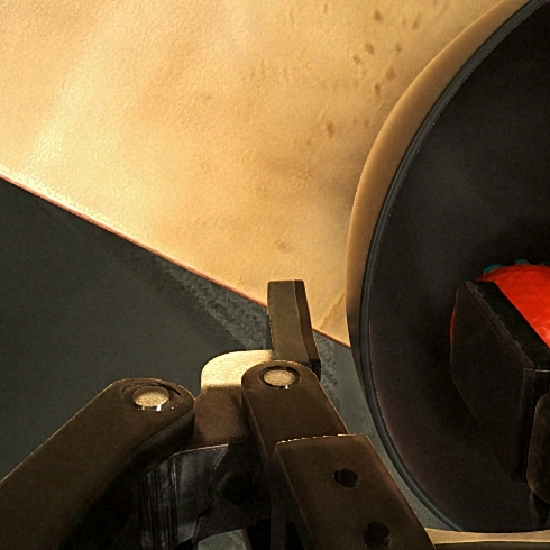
Need the left-right offset of the spot at pixel (244, 99) wrt the fingertips. (Unit: m) From here, 0.025 m left.
How much does the wrist need to advance for the fingertips to be even with the spot at pixel (244, 99) (m)? Still 0.076 m.
Give the up/down error between the gripper's forward axis and the spot at pixel (244, 99), measured in the wrist camera view. (Unit: m) Shift 0.034 m up to line up.
